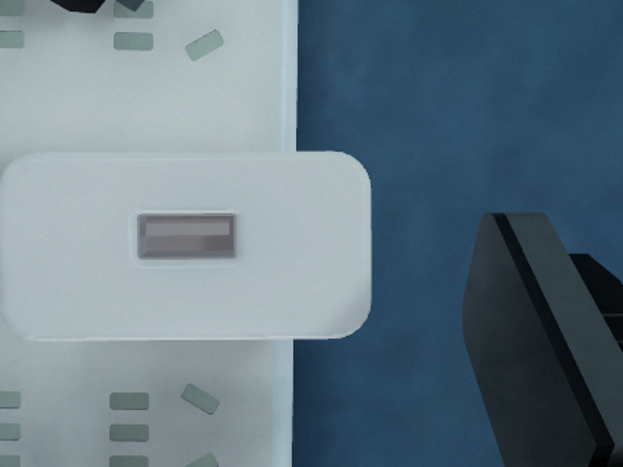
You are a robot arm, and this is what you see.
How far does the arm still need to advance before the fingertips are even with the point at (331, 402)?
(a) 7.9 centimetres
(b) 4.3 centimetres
b

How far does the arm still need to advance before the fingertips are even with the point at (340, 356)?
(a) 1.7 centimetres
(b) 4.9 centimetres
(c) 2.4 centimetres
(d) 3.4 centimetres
b

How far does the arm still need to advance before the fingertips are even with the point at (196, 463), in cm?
1.7 centimetres

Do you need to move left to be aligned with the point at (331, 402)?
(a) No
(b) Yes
a

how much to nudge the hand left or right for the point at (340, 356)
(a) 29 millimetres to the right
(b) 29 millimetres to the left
a

